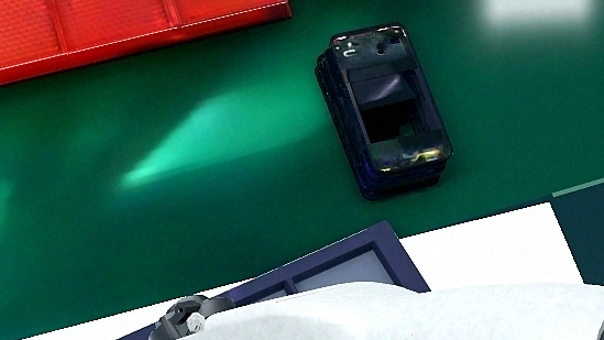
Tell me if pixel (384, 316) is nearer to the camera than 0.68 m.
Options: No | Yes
No

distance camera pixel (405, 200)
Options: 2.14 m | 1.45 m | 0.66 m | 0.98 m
1.45 m

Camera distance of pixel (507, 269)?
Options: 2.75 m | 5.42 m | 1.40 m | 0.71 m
1.40 m

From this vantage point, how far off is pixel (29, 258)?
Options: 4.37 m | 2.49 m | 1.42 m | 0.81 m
1.42 m

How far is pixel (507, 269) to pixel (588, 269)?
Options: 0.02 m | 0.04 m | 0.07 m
0.07 m

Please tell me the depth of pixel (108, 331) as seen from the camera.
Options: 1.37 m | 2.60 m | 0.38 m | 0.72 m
1.37 m

